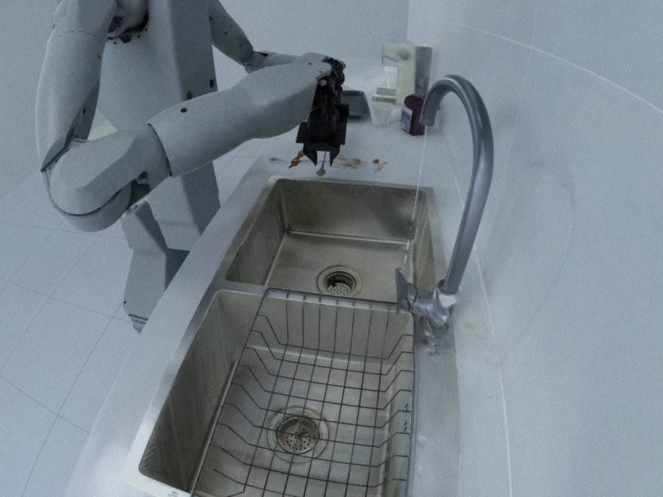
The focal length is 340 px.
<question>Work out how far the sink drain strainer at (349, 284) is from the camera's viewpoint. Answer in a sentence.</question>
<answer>The z-distance from the camera to the sink drain strainer at (349, 284) is 84.5 centimeters.</answer>
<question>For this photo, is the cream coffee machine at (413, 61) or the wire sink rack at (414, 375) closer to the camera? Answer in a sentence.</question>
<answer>In the comparison between the cream coffee machine at (413, 61) and the wire sink rack at (414, 375), the closer to the camera is the wire sink rack.</answer>
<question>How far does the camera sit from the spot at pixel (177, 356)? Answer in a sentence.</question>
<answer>By my estimate, the spot at pixel (177, 356) is 46.1 centimeters from the camera.</answer>
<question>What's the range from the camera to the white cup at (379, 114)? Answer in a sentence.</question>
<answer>The estimated depth of the white cup at (379, 114) from the camera is 113.3 centimeters.</answer>
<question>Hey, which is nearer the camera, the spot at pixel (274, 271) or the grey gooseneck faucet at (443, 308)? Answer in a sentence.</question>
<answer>When the spot at pixel (274, 271) and the grey gooseneck faucet at (443, 308) are compared by distance to the camera, the closer is the grey gooseneck faucet at (443, 308).</answer>
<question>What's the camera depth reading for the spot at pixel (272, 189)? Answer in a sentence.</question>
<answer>The distance between the camera and the spot at pixel (272, 189) comes out to 82.5 centimeters.</answer>
